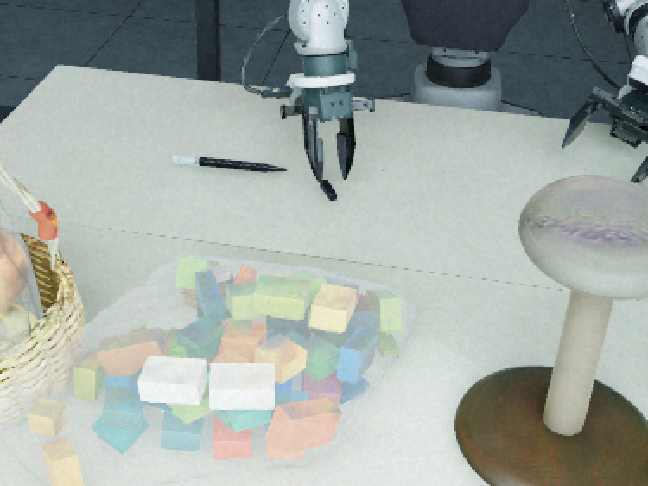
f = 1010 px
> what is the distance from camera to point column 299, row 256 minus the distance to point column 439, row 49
-41.0 centimeters
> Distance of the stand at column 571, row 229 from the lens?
70.8 centimeters
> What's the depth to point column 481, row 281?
104.0 centimeters
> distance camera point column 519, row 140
130.3 centimeters
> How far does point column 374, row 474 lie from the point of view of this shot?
80.9 centimeters
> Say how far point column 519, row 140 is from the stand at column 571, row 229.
61.2 centimeters
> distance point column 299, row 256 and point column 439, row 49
54.2 centimeters
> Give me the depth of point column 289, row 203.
115.0 centimeters
